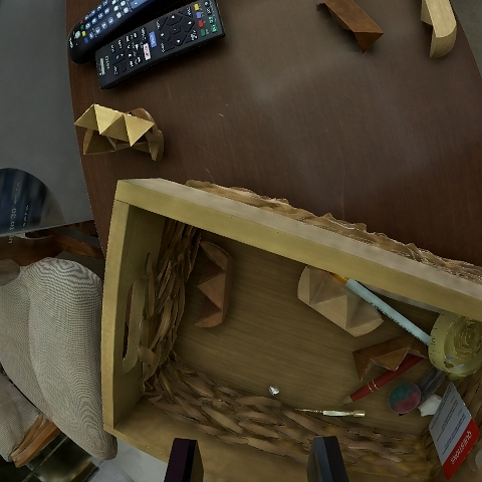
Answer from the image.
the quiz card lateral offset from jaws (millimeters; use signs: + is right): 171
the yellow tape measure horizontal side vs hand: right
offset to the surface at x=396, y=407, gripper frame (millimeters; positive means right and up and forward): [129, -114, 115]
